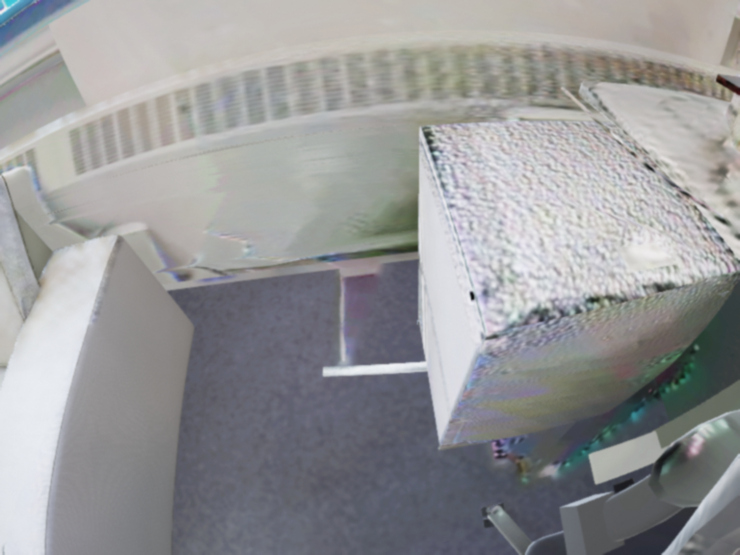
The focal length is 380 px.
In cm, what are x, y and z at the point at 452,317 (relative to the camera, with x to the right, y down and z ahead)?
(11.8, 5.7, 53.2)

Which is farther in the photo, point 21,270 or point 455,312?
point 21,270

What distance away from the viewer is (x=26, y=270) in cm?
62.1

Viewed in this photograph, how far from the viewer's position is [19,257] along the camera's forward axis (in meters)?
0.599

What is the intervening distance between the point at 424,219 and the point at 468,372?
321mm

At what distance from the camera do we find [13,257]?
578 mm

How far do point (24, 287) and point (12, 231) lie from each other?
0.131 m

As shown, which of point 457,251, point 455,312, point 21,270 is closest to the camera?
point 457,251

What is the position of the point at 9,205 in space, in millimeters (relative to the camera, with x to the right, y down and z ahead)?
(-811, -161, 567)

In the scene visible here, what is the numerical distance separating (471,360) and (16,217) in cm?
97.3

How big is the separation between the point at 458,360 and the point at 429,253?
229 mm

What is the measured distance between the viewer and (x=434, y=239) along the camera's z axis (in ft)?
1.995

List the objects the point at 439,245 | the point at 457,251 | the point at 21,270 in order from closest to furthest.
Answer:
the point at 457,251, the point at 439,245, the point at 21,270

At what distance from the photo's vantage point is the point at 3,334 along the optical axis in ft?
1.968

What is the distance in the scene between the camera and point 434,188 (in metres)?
0.569

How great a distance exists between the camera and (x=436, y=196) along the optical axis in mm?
559

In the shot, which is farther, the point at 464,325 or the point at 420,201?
the point at 420,201

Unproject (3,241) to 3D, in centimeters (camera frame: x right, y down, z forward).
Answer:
(-80.1, -7.9, 55.0)

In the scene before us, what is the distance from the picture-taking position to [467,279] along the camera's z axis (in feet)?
1.399

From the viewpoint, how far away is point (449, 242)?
50.4 centimetres

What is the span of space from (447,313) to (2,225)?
3.075 ft

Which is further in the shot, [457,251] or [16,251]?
[16,251]

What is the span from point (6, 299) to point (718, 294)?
4.483 feet
